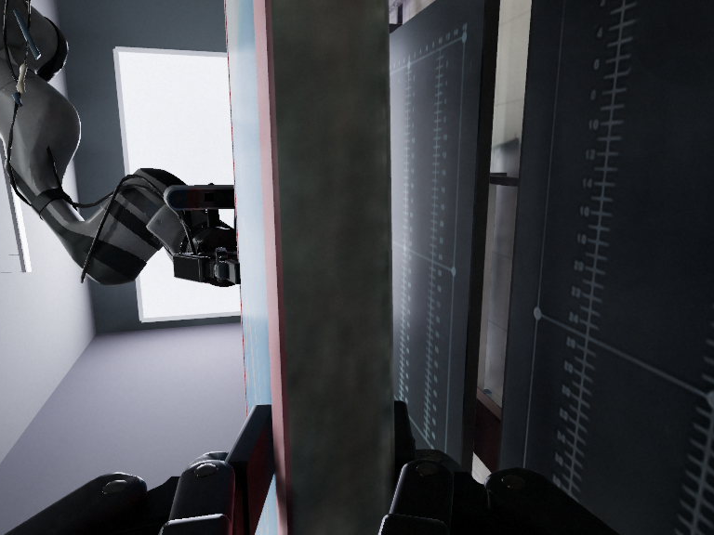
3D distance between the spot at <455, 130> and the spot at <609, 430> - 34.0 cm.
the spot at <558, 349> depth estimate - 39.1 cm.
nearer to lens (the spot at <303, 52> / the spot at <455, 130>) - The spot at <303, 52>.
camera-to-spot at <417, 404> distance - 69.9 cm.
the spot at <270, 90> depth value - 9.9 cm.
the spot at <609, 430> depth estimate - 34.2 cm.
